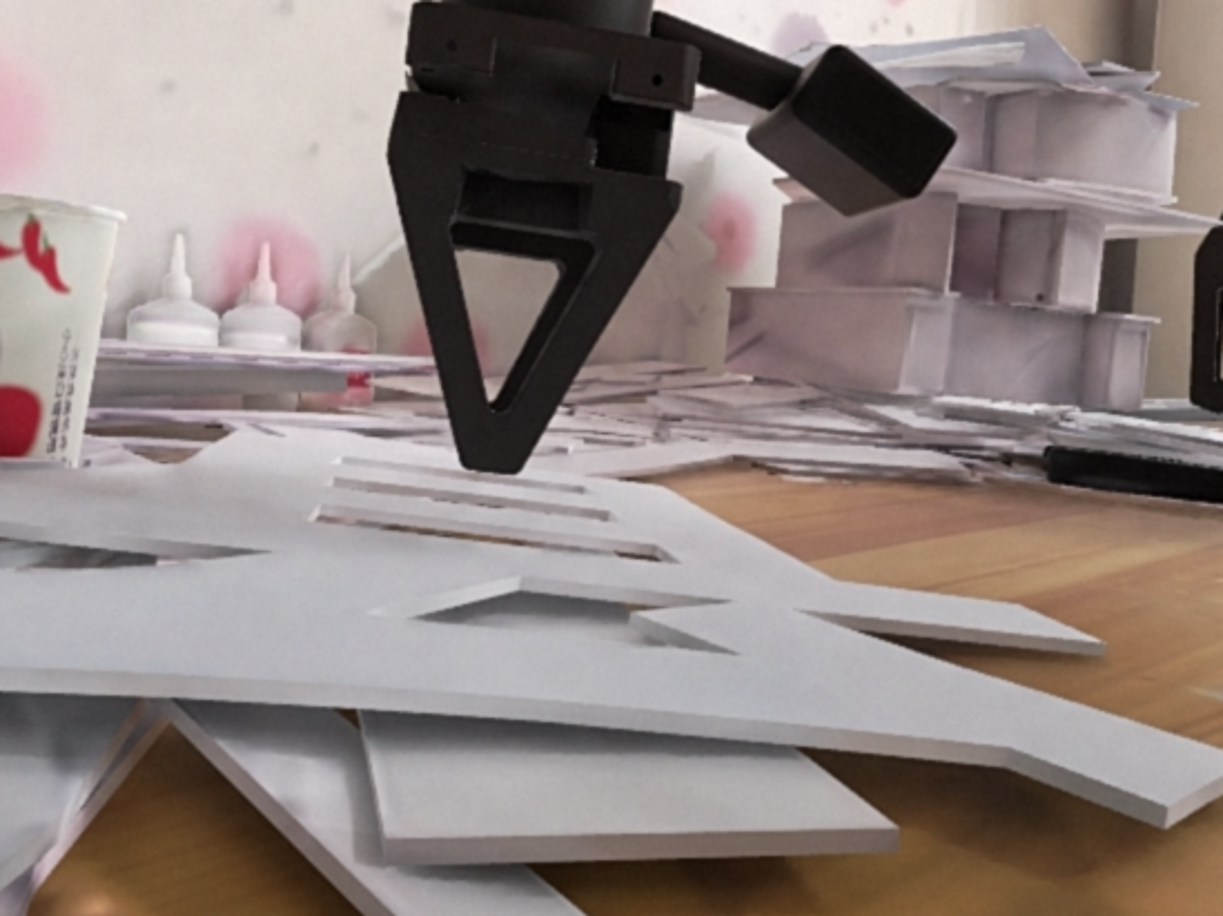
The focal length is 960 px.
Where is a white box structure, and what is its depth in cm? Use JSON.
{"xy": [936, 248], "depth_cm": 59.2}
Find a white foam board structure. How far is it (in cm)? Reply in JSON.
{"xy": [945, 328], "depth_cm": 60.2}
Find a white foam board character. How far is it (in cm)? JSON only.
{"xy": [749, 631], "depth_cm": 17.9}
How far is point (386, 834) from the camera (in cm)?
10.2
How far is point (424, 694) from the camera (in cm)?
12.6
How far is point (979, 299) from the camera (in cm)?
63.3
